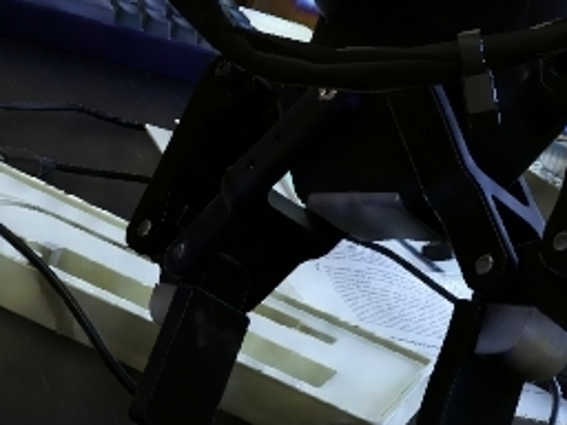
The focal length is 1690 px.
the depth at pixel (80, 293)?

about 55.3 centimeters

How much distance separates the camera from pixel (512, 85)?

about 38.0 centimeters

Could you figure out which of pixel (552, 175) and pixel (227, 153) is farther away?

pixel (552, 175)

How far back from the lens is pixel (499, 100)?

about 38.1 centimeters

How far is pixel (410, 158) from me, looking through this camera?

about 38.1 centimeters

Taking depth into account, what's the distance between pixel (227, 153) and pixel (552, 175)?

about 68.1 centimeters

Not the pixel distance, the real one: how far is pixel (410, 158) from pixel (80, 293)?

about 20.0 centimeters

